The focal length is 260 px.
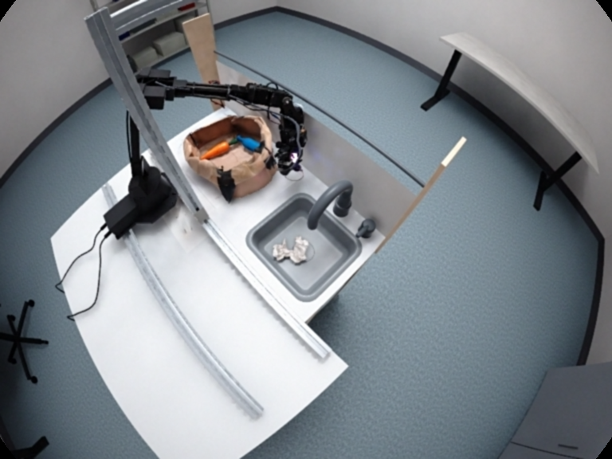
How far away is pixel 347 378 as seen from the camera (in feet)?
3.661

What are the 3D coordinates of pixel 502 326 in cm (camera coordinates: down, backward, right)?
(62.6, -122.2, 127.0)

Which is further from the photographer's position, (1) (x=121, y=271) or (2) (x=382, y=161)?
(2) (x=382, y=161)

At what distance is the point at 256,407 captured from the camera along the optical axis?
0.440 m

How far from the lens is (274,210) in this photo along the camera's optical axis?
65.0cm

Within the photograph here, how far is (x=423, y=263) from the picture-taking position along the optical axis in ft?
4.564

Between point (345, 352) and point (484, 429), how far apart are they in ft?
3.637

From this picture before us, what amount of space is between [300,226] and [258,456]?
1.192m

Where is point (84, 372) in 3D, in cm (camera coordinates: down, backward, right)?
(89.1, -97.6, -138.3)

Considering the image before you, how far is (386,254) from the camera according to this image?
4.614 feet

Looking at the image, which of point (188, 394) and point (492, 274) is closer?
point (188, 394)

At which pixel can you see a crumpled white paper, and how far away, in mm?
(300, 247), 664 mm

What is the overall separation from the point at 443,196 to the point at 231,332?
1628mm

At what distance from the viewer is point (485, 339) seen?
1192 mm

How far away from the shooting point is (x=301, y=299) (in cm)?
55.8

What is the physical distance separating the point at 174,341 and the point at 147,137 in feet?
1.494

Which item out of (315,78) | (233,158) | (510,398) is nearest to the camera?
(233,158)

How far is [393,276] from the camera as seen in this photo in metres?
1.352
